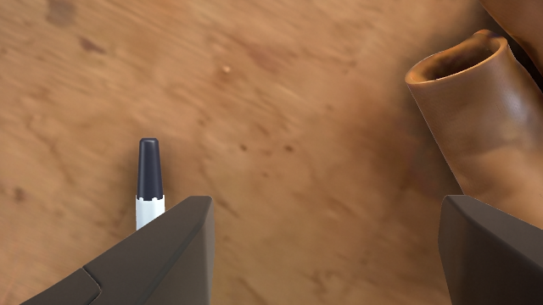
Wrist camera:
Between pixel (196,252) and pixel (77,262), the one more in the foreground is pixel (196,252).
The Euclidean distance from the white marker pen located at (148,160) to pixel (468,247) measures 102 millimeters.
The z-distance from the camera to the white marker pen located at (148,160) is 176 millimeters.
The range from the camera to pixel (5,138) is 182 millimeters.
